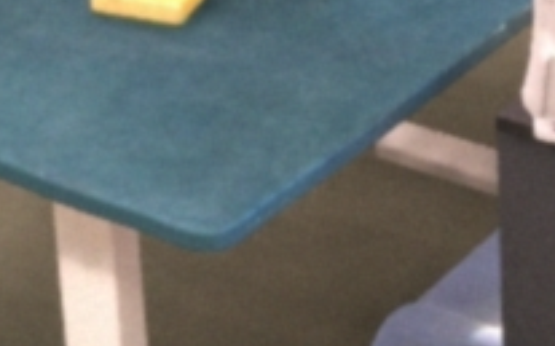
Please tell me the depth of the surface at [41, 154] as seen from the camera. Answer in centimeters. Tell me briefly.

The depth at the surface at [41, 154] is 425 centimetres.

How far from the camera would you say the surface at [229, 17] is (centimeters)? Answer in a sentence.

From the lens, the surface at [229, 17] is about 447 centimetres away.

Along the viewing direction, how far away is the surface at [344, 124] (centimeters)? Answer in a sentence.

In this image, the depth of the surface at [344, 124] is roughly 427 centimetres.

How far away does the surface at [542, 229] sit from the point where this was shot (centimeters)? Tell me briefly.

The depth of the surface at [542, 229] is 430 centimetres.

